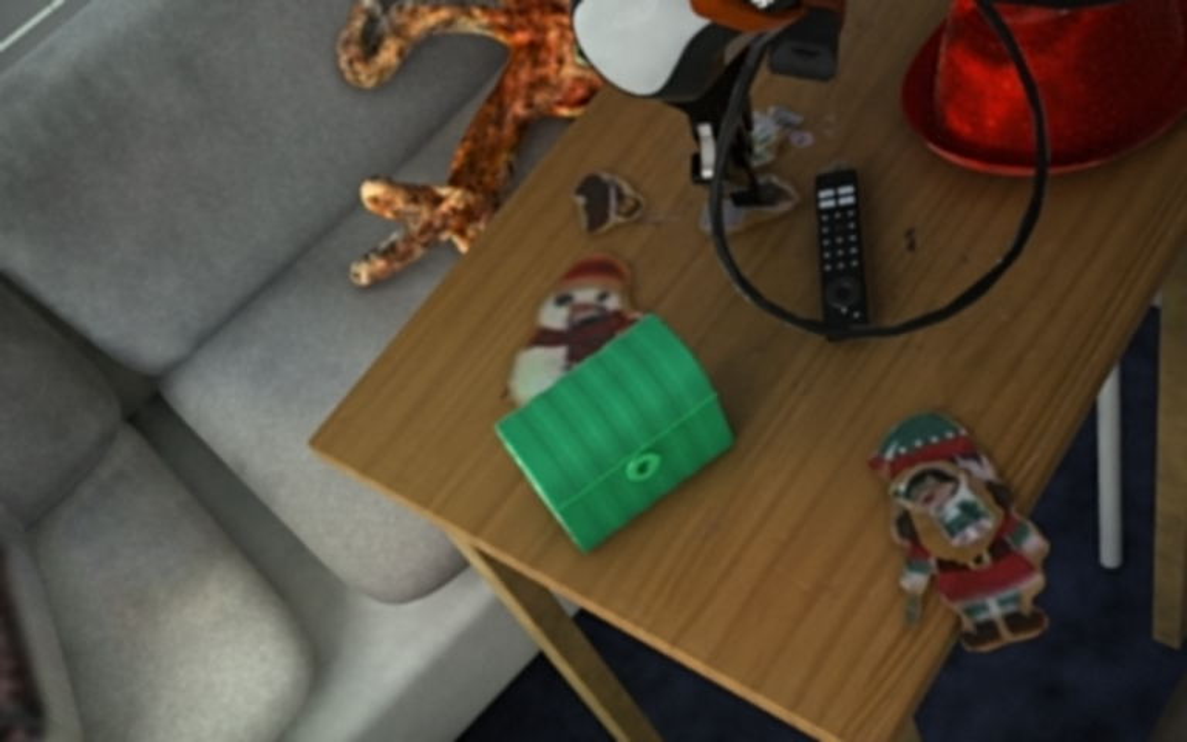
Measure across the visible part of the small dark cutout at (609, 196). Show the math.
True size ≈ 4.6 cm
Opposite edges: (578, 207), (631, 189)
Size in the image = √((631 − 578)² + (207 − 189)²) = 56 px
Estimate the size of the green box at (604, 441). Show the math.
True size ≈ 12.8 cm
Opposite edges: (537, 490), (703, 371)
Size in the image = √((703 − 537)² + (490 − 371)²) = 204 px
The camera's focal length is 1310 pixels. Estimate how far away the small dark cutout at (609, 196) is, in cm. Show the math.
Distance from the camera = focal length × true size ÷ size in the image = 1310 × 4.6 ÷ 56 = 107.6 cm
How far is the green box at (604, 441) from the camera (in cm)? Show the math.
Distance from the camera = focal length × true size ÷ size in the image = 1310 × 12.8 ÷ 204 = 82.2 cm
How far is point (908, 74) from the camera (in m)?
1.019
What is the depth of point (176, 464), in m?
1.963
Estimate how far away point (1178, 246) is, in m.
0.879
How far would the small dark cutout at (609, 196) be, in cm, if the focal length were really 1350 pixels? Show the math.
Distance from the camera = focal length × true size ÷ size in the image = 1350 × 4.6 ÷ 56 = 110.9 cm
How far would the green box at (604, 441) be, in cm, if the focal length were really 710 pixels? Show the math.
Distance from the camera = focal length × true size ÷ size in the image = 710 × 12.8 ÷ 204 = 44.5 cm
